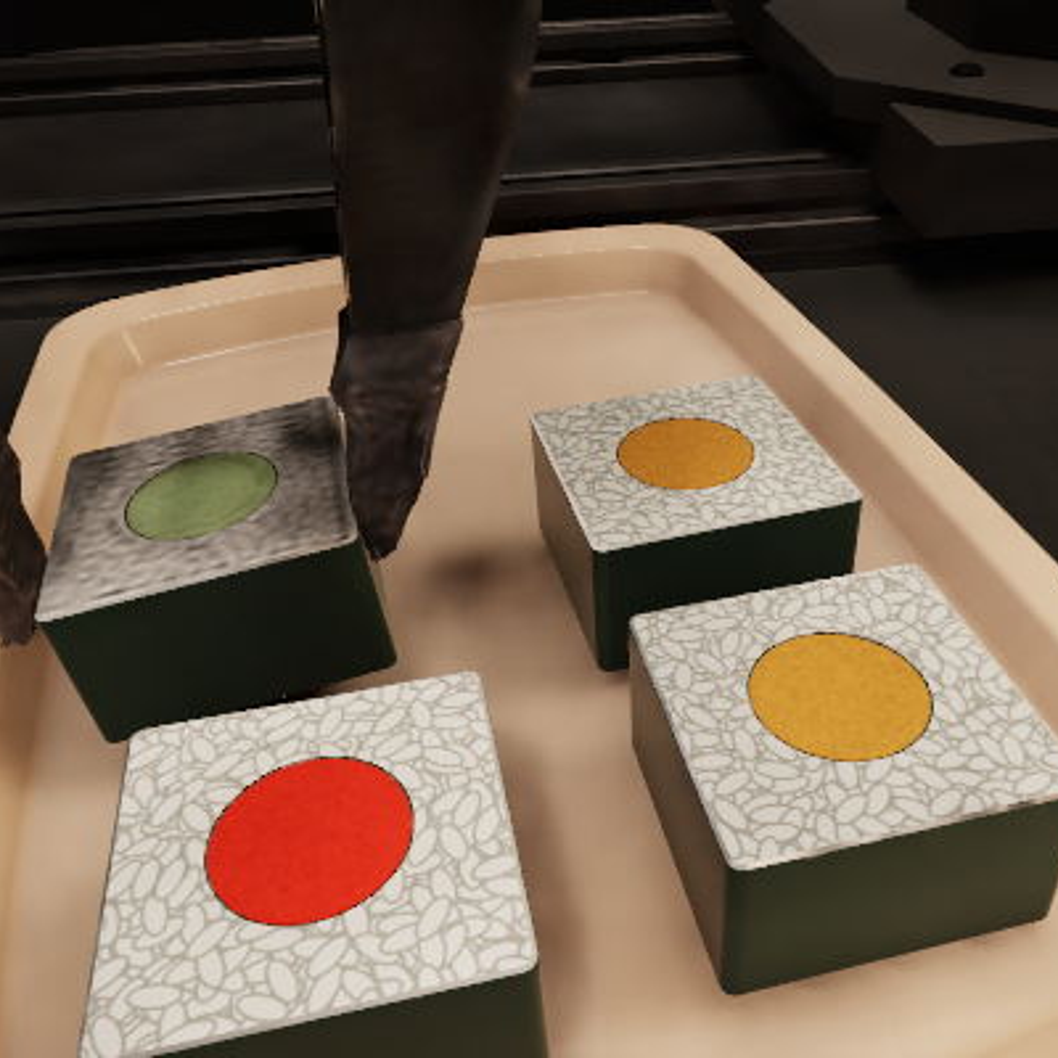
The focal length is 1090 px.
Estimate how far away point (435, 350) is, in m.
0.115
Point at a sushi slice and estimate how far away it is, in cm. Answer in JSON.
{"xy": [853, 797], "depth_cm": 10.2}
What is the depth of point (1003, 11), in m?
0.266
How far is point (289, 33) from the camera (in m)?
0.452
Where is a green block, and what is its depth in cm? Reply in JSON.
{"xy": [175, 593], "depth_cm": 12.1}
